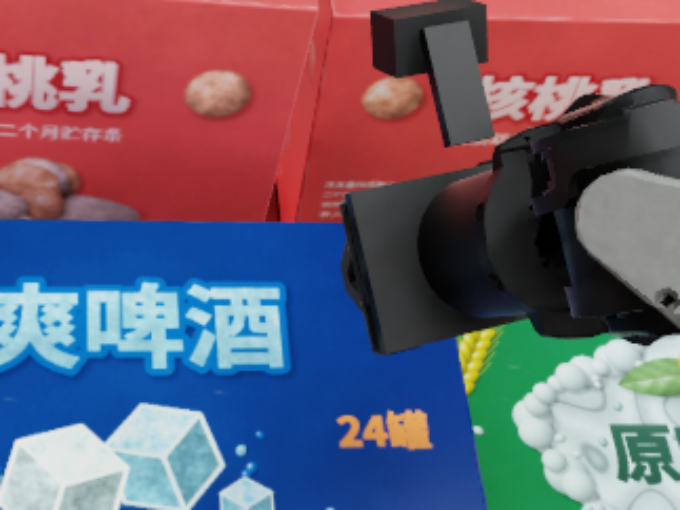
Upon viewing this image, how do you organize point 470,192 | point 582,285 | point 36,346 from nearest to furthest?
point 582,285
point 470,192
point 36,346

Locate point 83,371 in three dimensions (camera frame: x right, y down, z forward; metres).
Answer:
(-0.131, 0.060, 0.664)

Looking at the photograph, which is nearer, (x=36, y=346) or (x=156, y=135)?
(x=36, y=346)

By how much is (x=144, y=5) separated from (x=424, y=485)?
327 millimetres

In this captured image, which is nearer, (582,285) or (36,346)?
(582,285)

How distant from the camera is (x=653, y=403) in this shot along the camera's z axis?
2.805ft

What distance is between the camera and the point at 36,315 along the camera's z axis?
0.68m

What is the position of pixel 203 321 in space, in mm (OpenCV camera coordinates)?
(-73, 35, 693)

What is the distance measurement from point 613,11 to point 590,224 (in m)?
0.52

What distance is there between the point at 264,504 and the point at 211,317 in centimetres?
10.9

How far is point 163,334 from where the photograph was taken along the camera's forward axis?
68.5 centimetres

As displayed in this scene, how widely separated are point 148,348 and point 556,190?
0.33m

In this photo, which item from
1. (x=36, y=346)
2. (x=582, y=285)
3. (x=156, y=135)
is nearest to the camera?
(x=582, y=285)

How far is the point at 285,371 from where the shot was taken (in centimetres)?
68.3

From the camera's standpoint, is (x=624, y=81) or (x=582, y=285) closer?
(x=582, y=285)

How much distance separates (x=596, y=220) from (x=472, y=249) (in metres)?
0.10

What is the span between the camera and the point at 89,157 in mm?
868

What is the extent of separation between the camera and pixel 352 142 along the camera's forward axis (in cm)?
93.1

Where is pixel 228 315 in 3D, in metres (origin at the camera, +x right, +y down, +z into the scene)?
(-0.060, 0.032, 0.698)

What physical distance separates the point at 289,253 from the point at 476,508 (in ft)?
0.57

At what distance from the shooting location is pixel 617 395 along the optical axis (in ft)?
2.80

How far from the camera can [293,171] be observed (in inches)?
39.46

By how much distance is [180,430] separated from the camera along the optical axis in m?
0.65
